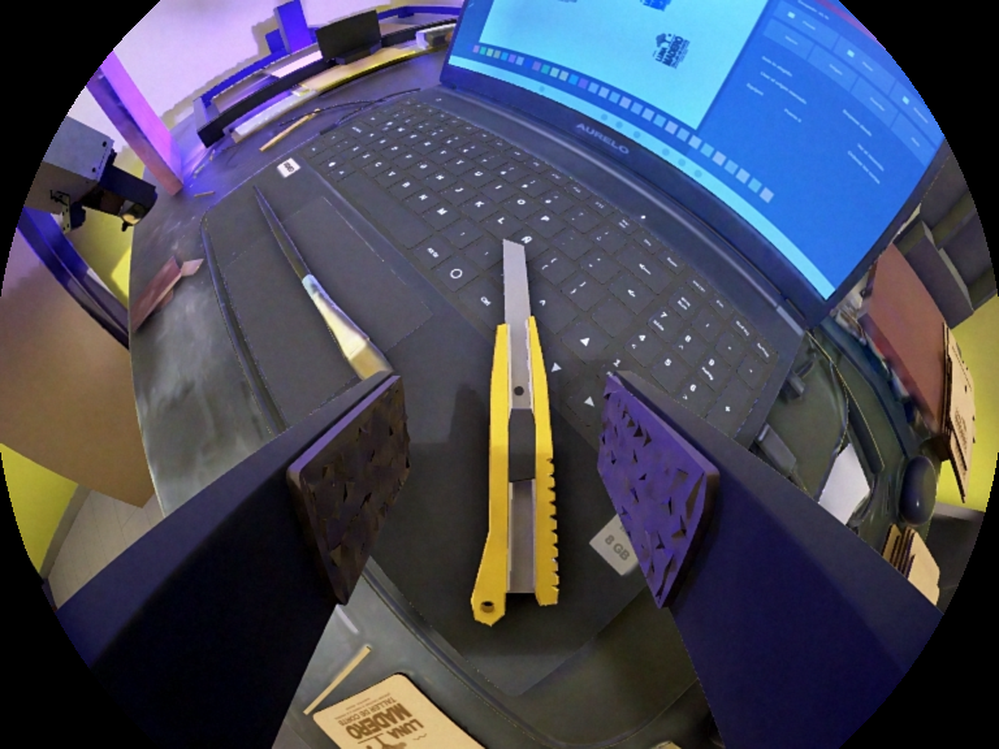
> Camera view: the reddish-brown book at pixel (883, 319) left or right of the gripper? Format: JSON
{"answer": "right"}
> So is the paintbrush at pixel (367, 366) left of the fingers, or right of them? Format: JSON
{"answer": "left"}
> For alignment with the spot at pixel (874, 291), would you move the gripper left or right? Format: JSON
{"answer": "right"}
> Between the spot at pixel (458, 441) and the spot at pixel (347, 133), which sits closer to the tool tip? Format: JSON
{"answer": "spot at pixel (458, 441)"}
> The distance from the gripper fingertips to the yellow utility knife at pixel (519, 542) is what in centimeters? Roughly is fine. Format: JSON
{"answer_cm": 5}
